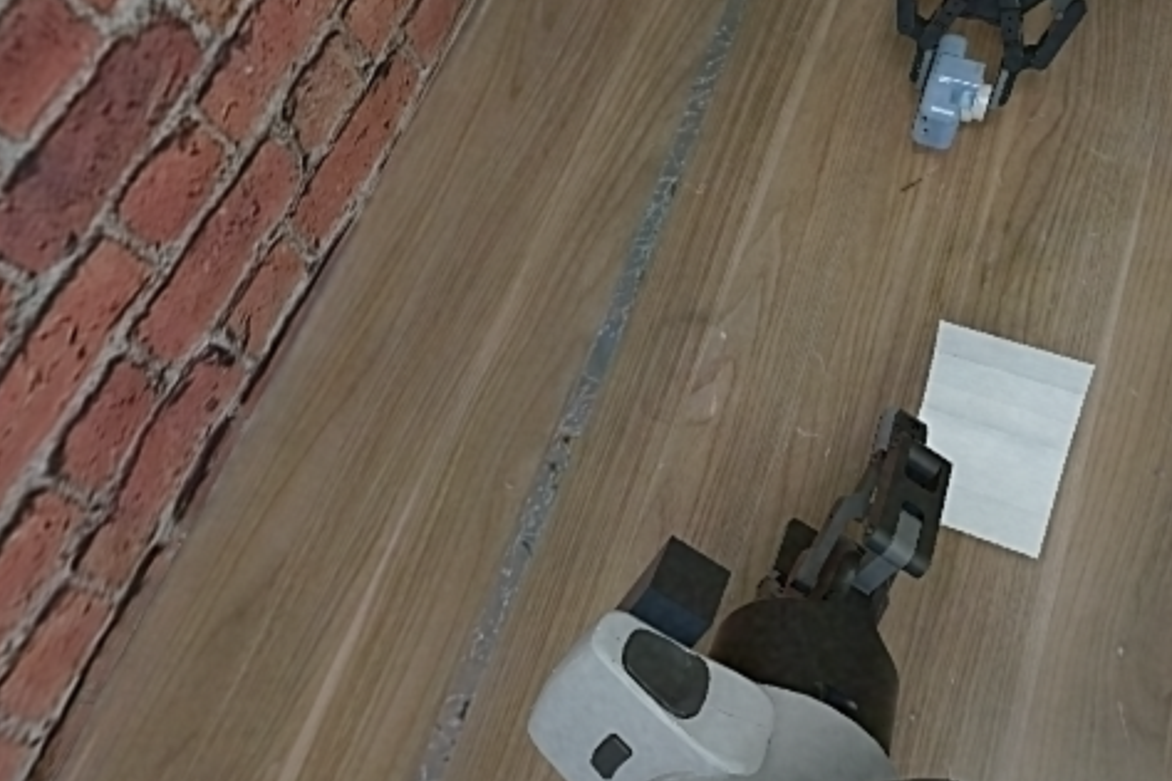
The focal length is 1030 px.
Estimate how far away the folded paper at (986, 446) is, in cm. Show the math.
Real size: about 13.1 cm
Opposite edges: (962, 529), (1017, 342)
Apparent size = sqrt((1017 - 962)^2 + (529 - 342)^2) = 195 px
Distance from the camera = focal length * real size / apparent size = 1030 * 13.1 / 195 = 69.2 cm
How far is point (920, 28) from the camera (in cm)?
76.7
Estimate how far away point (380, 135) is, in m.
0.92
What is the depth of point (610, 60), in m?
0.94
